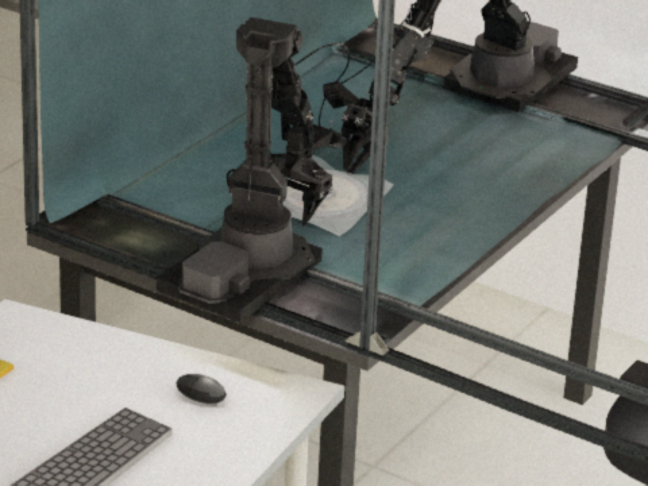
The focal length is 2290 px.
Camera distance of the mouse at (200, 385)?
Approx. 12.7 feet.
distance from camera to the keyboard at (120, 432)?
Approx. 12.4 feet.
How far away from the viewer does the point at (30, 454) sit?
Approx. 12.3 feet.
